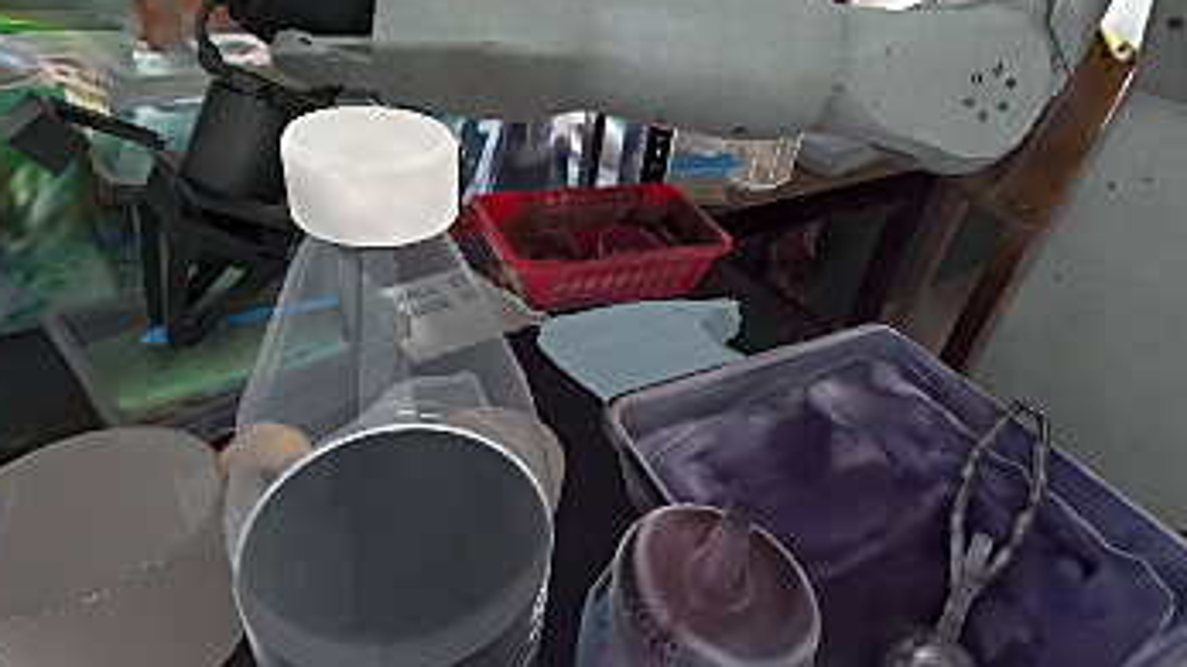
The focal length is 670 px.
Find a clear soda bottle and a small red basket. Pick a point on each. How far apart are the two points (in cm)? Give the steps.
Clear soda bottle: at (401, 501), depth ≈ 14.9 cm
Small red basket: at (614, 203), depth ≈ 62.7 cm
Difference in the image plane ≈ 13.6 cm
Depth difference = 62.7 − 14.9 = 47.8 cm
Distance = √(difference in the image plane² + depth difference²) = √(13.6² + 47.8²) = 49.7 cm
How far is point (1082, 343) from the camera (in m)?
0.51
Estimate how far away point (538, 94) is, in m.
0.41
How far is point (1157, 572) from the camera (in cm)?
35.7
